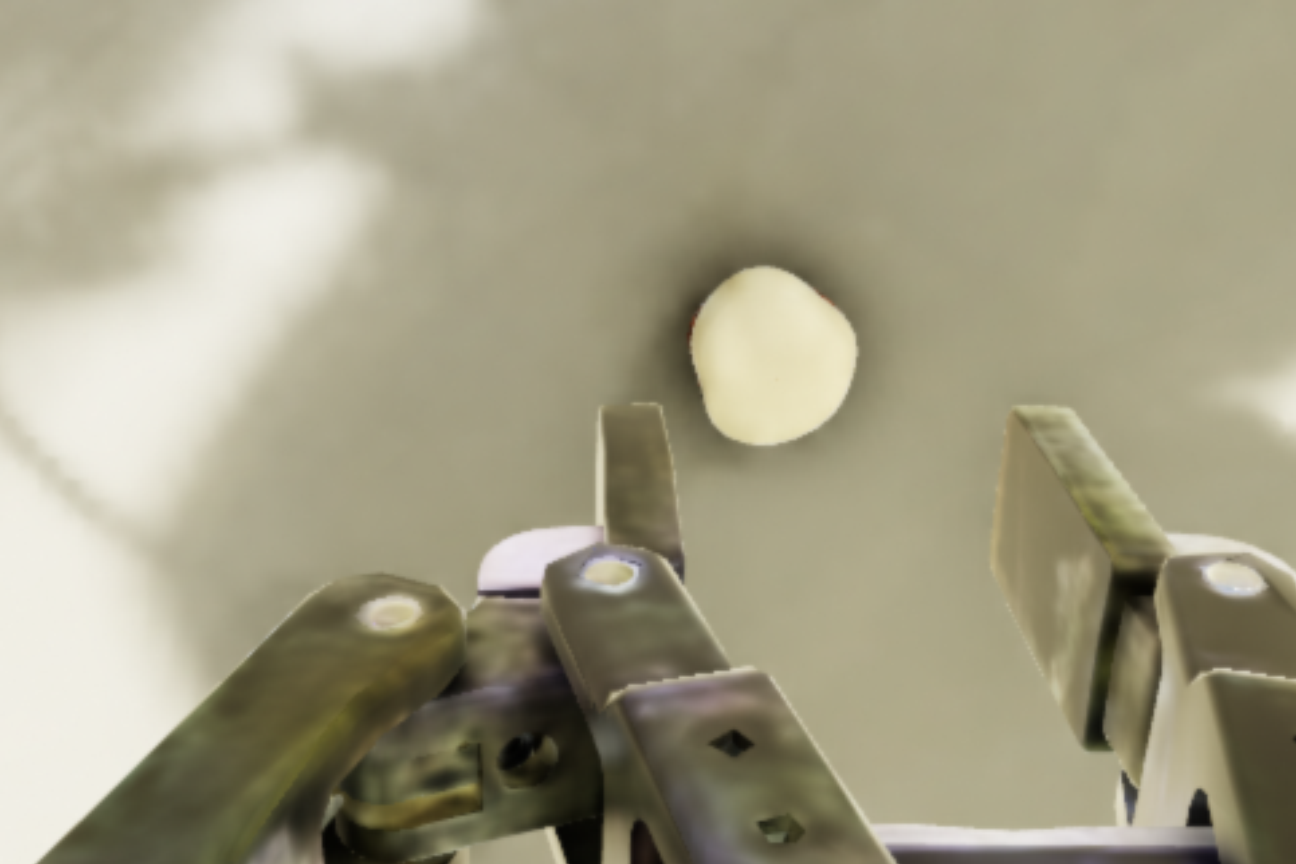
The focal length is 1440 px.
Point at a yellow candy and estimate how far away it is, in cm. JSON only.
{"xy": [758, 328], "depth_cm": 19.8}
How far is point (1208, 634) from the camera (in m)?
0.12
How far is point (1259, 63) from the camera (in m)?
0.20
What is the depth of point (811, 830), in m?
0.09
